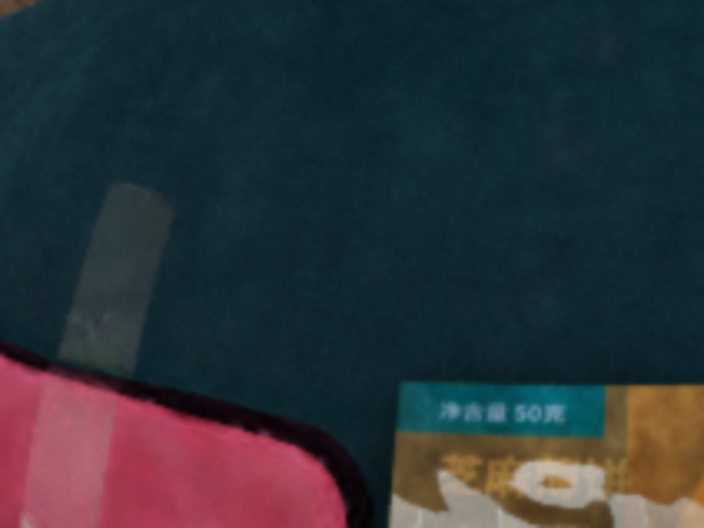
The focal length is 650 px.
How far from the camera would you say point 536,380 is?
0.610 ft

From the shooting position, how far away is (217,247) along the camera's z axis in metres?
0.259

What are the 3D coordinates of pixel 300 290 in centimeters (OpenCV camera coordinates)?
(-1.9, 0.9, 23.4)

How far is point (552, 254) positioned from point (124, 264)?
18.5cm

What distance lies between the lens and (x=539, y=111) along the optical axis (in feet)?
0.725

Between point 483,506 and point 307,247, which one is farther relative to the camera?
point 307,247

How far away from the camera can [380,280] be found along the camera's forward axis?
0.726 feet

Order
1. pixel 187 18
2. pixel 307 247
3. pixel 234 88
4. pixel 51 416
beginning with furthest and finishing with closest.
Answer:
pixel 187 18, pixel 234 88, pixel 51 416, pixel 307 247

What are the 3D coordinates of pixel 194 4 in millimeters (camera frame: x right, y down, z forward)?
(-94, -140, 338)

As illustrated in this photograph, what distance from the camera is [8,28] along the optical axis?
1.472 feet

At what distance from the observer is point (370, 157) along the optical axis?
243mm

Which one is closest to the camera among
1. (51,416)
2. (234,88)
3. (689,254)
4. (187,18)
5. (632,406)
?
(632,406)

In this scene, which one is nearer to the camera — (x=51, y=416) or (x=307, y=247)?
(x=307, y=247)

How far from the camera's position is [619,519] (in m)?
0.140

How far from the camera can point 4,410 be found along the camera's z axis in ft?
0.923

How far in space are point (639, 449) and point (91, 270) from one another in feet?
0.802

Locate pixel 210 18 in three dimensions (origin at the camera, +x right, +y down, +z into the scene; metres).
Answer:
(-0.080, -0.127, 0.325)

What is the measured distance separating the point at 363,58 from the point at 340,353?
4.95 inches

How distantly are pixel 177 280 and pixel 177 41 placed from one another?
0.466ft

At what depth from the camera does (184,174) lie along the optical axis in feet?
0.931

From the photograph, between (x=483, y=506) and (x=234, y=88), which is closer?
(x=483, y=506)

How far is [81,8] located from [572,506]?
422 millimetres

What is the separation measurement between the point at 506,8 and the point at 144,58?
0.654ft
